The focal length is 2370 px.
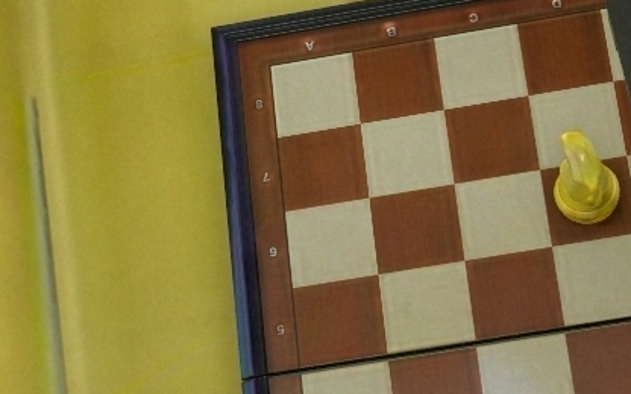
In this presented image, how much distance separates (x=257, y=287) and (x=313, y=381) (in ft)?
0.157

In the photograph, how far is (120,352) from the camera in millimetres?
989

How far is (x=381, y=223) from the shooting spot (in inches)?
37.93

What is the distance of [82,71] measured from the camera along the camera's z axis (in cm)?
105.1

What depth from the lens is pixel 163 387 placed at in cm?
97.8

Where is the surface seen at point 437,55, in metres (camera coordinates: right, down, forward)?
(0.051, -0.059, 0.993)

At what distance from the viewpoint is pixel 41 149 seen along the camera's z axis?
3.405 feet

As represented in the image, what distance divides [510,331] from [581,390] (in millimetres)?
37

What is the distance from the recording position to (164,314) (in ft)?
3.257

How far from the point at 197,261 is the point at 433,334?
117mm

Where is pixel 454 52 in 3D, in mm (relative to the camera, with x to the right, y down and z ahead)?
(58, -61, 992)

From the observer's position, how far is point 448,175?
0.968 m

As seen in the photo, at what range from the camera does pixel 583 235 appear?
945mm

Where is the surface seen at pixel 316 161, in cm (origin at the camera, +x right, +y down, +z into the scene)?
(0.0, -1.5, 98.1)

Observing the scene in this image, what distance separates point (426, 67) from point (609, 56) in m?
0.075

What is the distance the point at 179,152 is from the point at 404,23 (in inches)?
4.43

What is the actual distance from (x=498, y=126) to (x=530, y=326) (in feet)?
0.295

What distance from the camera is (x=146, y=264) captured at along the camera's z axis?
3.295 ft
